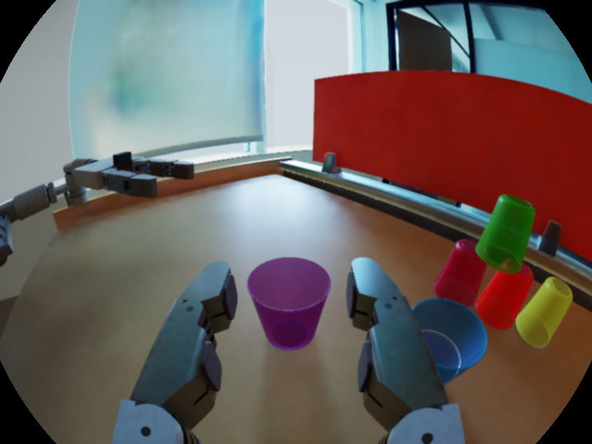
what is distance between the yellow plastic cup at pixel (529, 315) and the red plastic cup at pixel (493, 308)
68 mm
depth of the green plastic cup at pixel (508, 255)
184 mm
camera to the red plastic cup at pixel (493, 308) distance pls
208 mm
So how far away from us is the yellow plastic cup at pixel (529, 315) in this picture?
171 mm
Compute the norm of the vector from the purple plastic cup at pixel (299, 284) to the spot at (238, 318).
92 mm
